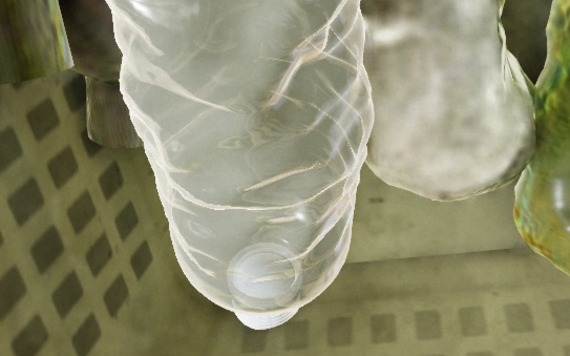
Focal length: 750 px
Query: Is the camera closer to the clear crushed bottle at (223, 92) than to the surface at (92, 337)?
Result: yep
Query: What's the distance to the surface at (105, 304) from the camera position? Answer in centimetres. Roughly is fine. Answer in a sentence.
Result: The surface at (105, 304) has a depth from the camera of 29 cm.
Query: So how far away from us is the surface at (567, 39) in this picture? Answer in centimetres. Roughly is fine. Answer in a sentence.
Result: Along the camera's viewing axis, the surface at (567, 39) is 25 cm out.
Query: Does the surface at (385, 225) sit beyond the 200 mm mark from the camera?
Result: yep
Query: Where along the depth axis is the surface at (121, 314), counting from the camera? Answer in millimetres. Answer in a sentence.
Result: The distance between the lens and the surface at (121, 314) is 299 mm.
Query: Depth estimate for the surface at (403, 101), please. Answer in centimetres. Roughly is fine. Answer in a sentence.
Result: The z-distance from the camera to the surface at (403, 101) is 25 cm.
